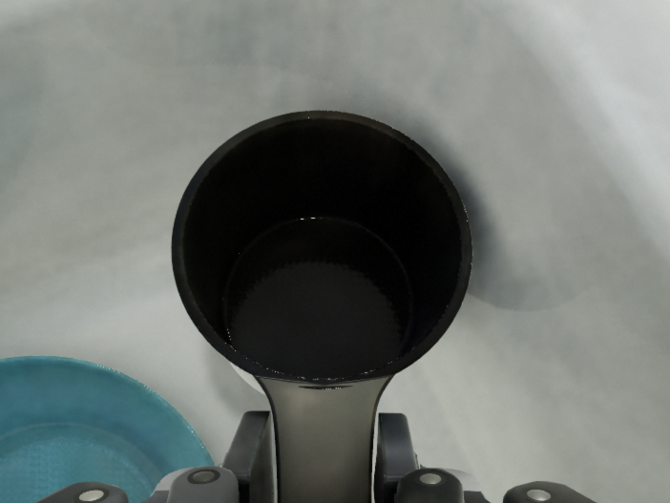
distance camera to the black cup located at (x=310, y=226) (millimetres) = 236
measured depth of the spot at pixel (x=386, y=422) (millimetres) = 156
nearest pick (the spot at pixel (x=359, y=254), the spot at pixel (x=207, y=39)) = spot at pixel (x=207, y=39)
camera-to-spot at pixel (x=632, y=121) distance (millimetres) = 124
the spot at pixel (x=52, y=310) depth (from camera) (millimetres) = 286
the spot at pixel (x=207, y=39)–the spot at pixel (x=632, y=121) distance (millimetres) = 116
